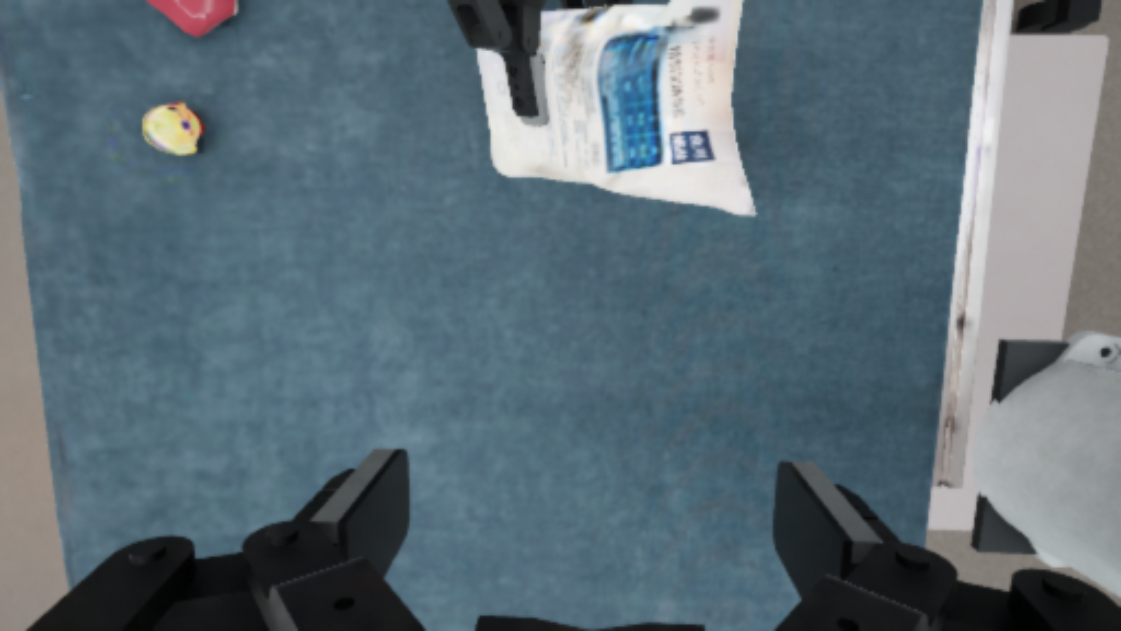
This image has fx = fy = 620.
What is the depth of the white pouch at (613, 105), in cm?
30.7
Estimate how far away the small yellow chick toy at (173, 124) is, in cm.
47.4
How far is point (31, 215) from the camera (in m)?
0.493
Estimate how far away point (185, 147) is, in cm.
45.8
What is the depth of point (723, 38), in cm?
28.6
